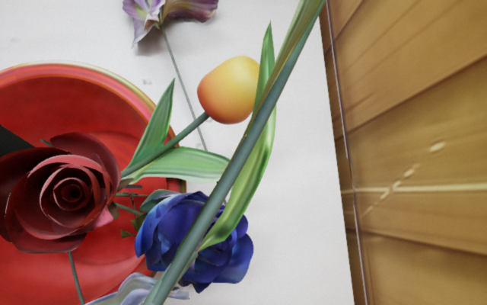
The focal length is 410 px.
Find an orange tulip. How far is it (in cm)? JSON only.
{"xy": [229, 101], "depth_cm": 23.3}
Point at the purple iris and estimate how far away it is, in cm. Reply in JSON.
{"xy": [144, 20], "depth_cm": 43.8}
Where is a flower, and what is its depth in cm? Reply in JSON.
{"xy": [257, 147], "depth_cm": 13.0}
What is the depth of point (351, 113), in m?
0.467
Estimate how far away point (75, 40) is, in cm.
47.4
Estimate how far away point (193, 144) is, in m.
0.467
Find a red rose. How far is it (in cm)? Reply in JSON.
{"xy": [40, 223], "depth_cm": 18.8}
